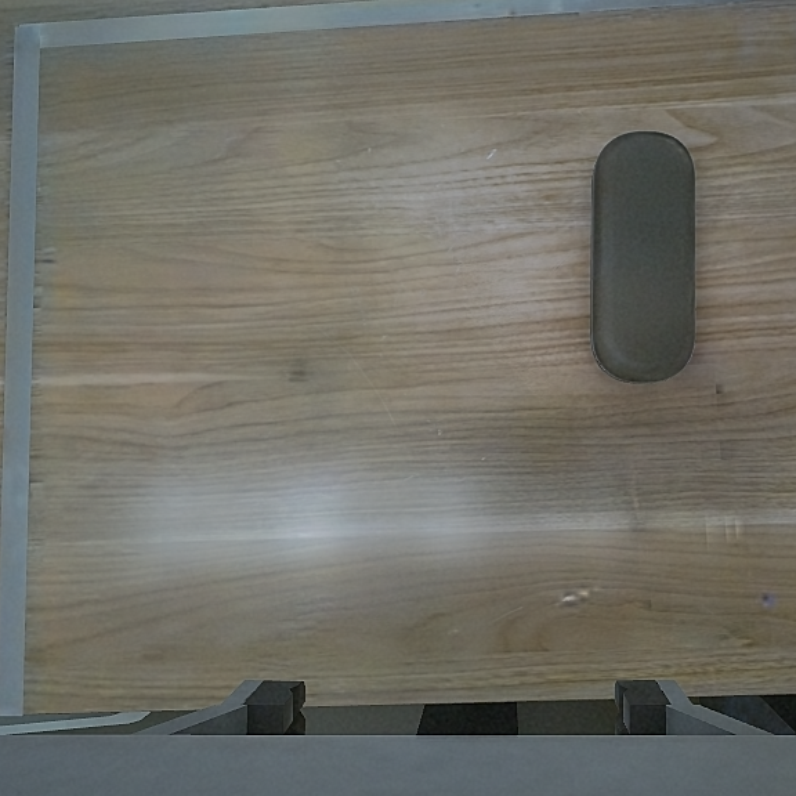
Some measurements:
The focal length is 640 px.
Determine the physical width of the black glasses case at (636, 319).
The physical width of the black glasses case at (636, 319) comes out to 6.4 cm.

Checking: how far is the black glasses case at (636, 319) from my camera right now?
The range from the camera to the black glasses case at (636, 319) is 38.8 cm.

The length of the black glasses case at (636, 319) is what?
Judging from the image, the black glasses case at (636, 319) is about 15.7 cm long.

